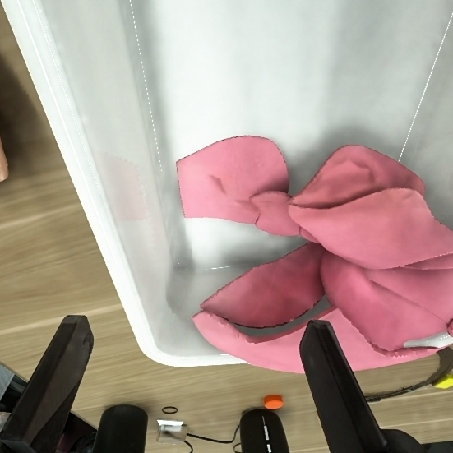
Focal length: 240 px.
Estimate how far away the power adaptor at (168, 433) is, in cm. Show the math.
True size: about 6.6 cm
Edges: (157, 433), (186, 435)
Size in pixels = sqrt((186 - 157)^2 + (435 - 433)^2) = 29 px
Depth = focal length * true size / size in pixels = 240 * 6.6 / 29 = 54.6 cm
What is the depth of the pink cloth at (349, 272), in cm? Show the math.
True size: about 18.0 cm
Edges: (338, 148), (359, 370)
Size in pixels = sqrt((359 - 338)^2 + (370 - 148)^2) = 223 px
Depth = focal length * true size / size in pixels = 240 * 18.0 / 223 = 19.4 cm
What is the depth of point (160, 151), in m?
0.207
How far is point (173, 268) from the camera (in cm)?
26.8
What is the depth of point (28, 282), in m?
0.294
